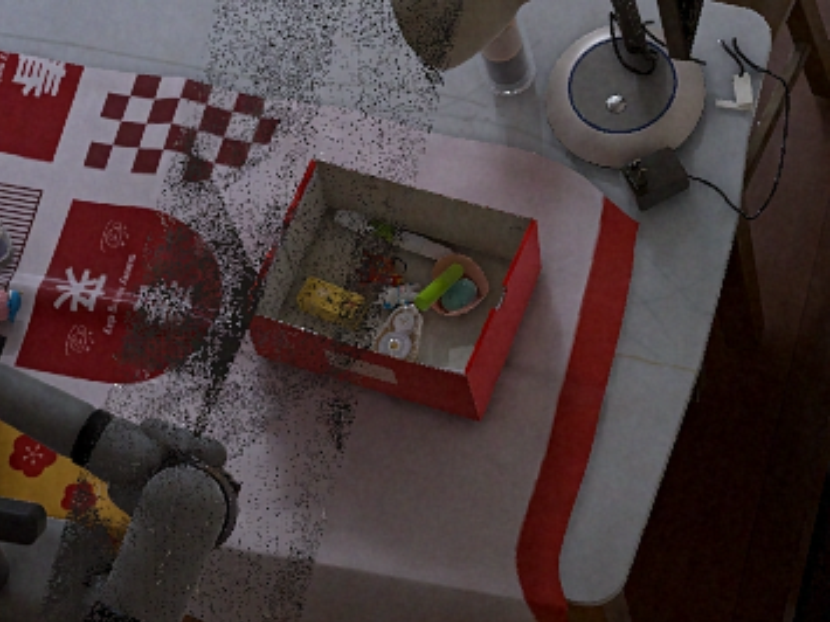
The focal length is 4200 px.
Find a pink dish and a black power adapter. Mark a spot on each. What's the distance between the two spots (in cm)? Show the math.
Pink dish: pixel (468, 263), depth ≈ 454.2 cm
Black power adapter: pixel (662, 171), depth ≈ 453.0 cm
Offset in the image plane ≈ 23.1 cm
Depth offset = 454.2 - 453.0 = 1.2 cm
Straight-line distance = sqrt(offset in the image plane^2 + depth offset^2) = sqrt(23.1^2 + 1.2^2) = 23.1 cm
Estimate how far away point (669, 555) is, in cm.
519.8
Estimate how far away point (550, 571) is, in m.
4.409
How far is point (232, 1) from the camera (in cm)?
476.0
